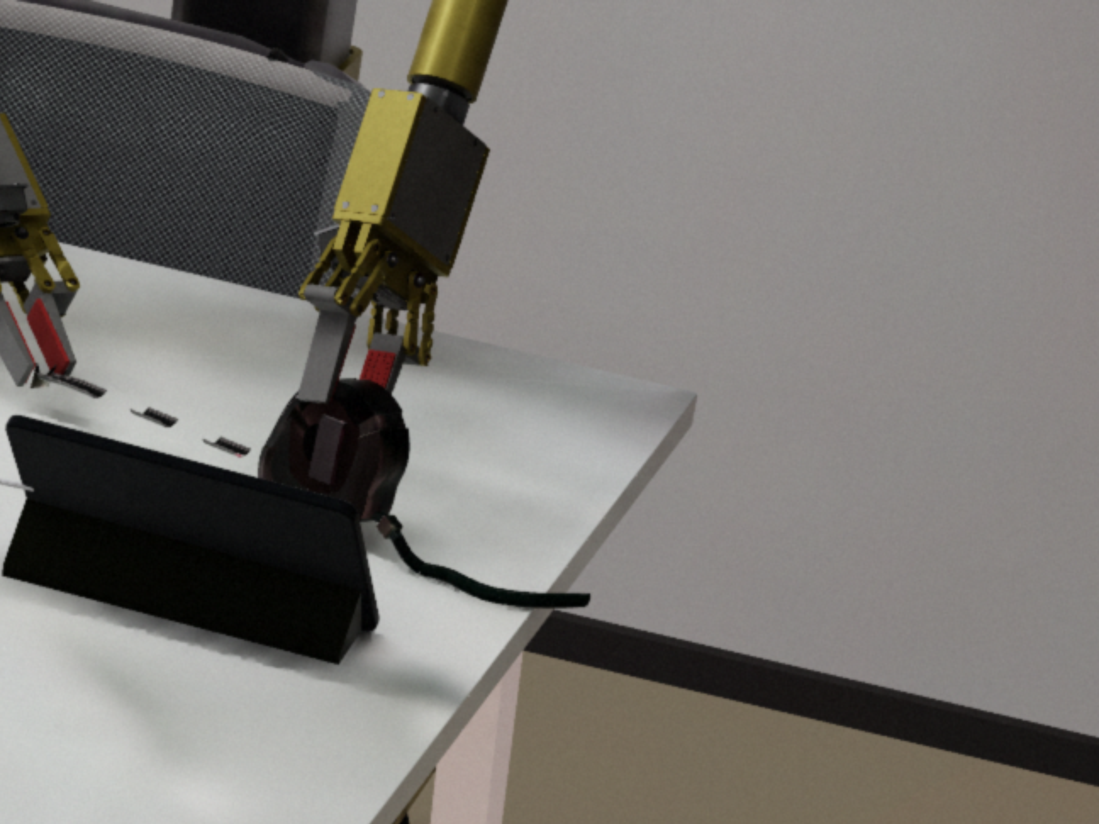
In the real world, how long is the black tablet?
A: 0.23 m B: 0.13 m C: 0.75 m D: 0.42 m
A
How far is the black tape measure from where the picture was taken?
A: 1.02 m B: 3.52 m C: 1.90 m
B
Tell me the distance from the camera to the black tablet.
A: 3.38 m B: 5.26 m
A
